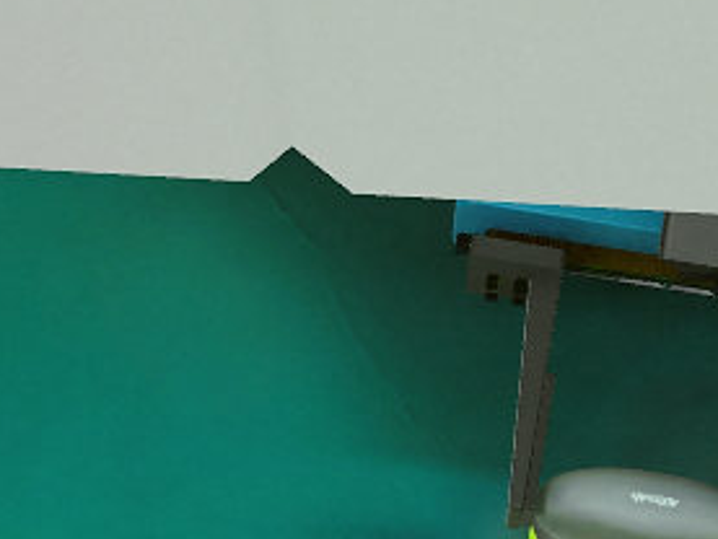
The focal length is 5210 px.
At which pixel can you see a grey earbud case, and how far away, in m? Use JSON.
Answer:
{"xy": [579, 524], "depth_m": 1.473}

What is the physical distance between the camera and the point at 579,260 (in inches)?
59.18

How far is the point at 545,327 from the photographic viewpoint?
1489 millimetres

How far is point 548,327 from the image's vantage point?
58.62 inches

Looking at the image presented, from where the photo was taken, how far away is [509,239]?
1504 mm
